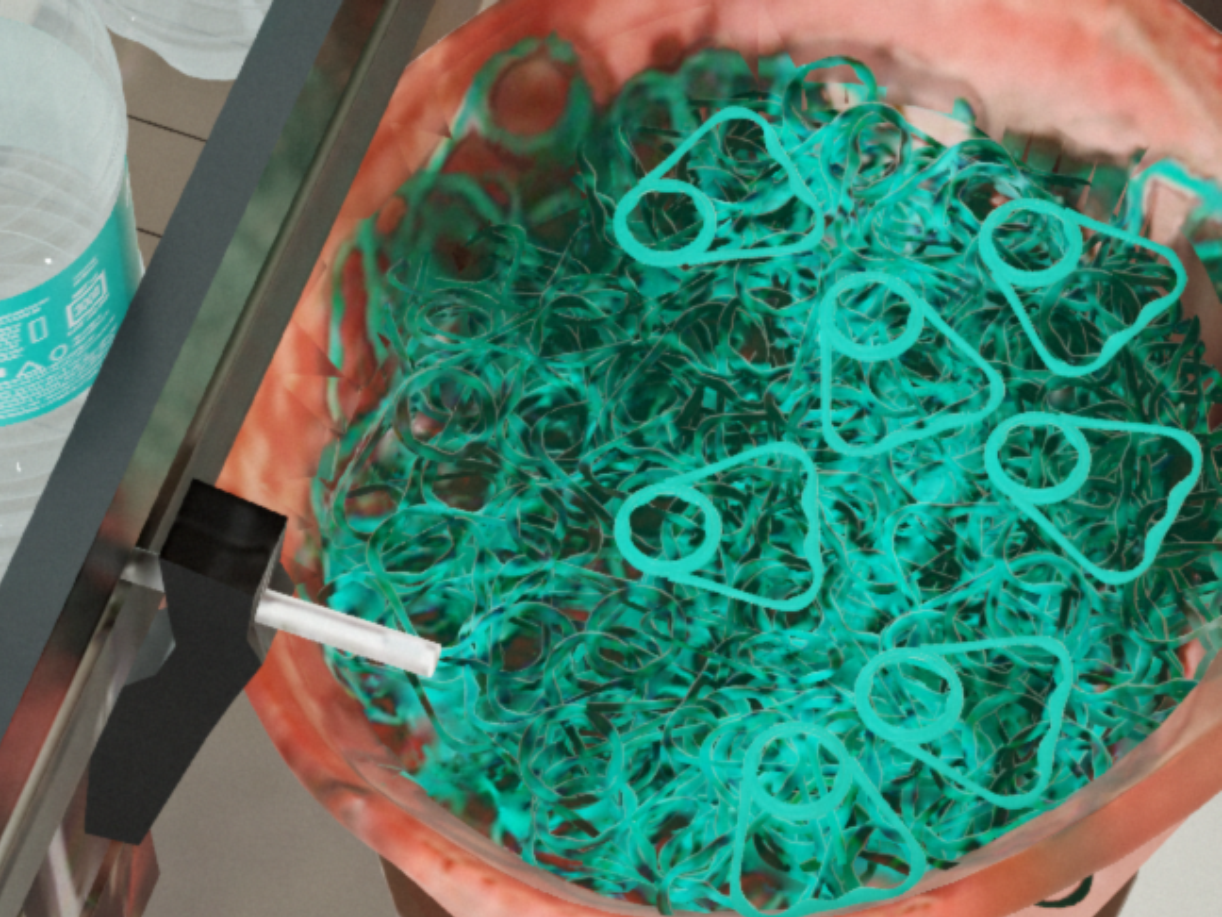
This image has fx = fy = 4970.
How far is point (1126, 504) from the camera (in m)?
1.532
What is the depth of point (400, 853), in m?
1.480
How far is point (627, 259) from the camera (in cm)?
161.9
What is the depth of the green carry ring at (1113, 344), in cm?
165.7
